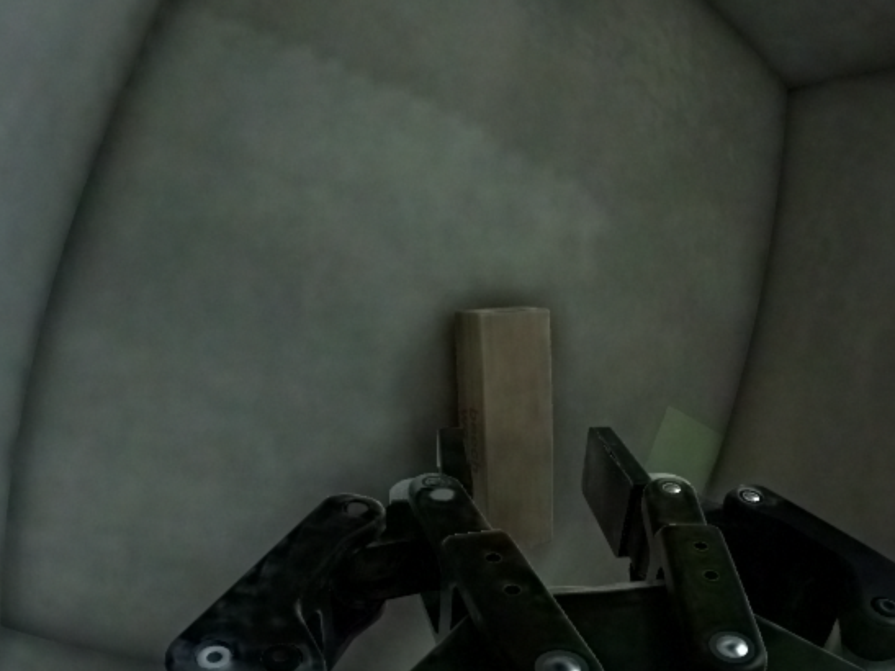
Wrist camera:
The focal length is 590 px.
Measured against the claw, the point at (650, 123) lies right.
Right now, the point at (673, 339) is 93 millimetres from the gripper tips.
Measured left/right from the fingertips, the point at (822, 465) sits 133 millimetres to the right.
